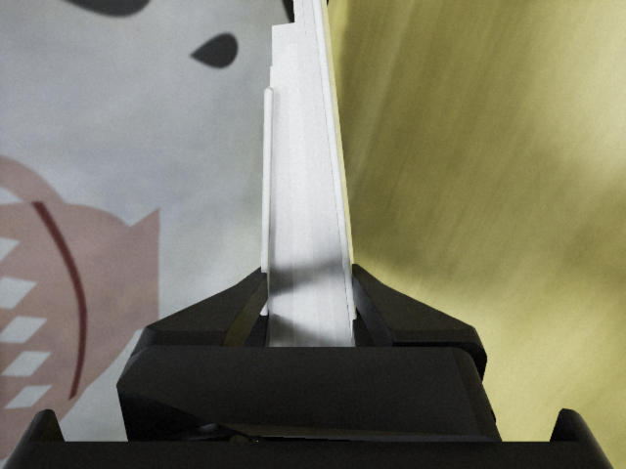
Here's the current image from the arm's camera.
- the spot at <368, 210> lateral position vs fingertips: 4 cm to the right
- end effector aim correction toward the spot at <0, 396>: 20 cm to the left and 15 cm down
- L/R of the spot at <258, 169> w.r.t. gripper: Left
- TCP to the spot at <0, 396> along tool axis: 8 cm
- the spot at <368, 210> offset from fingertips along pointing direction: 16 cm
